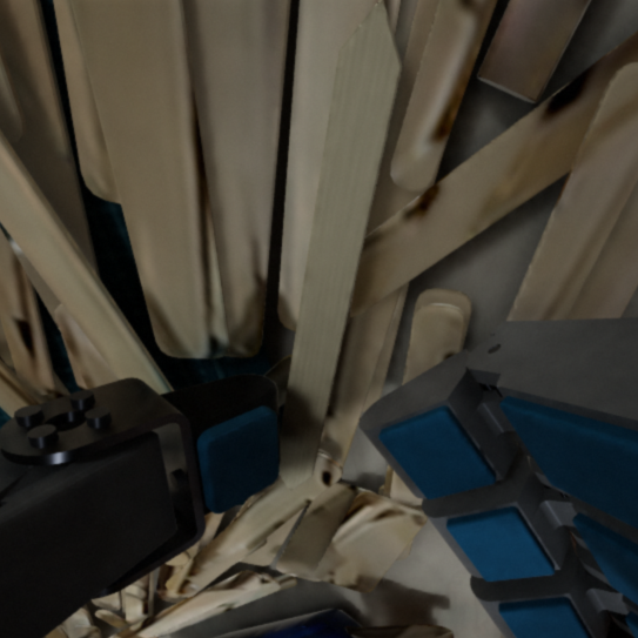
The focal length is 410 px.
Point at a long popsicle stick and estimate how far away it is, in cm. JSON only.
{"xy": [362, 96], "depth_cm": 7.5}
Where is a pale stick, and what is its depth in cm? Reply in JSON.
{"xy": [18, 183], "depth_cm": 7.9}
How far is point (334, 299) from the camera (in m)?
0.094
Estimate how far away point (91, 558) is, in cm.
7.2
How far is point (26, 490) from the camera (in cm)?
6.3
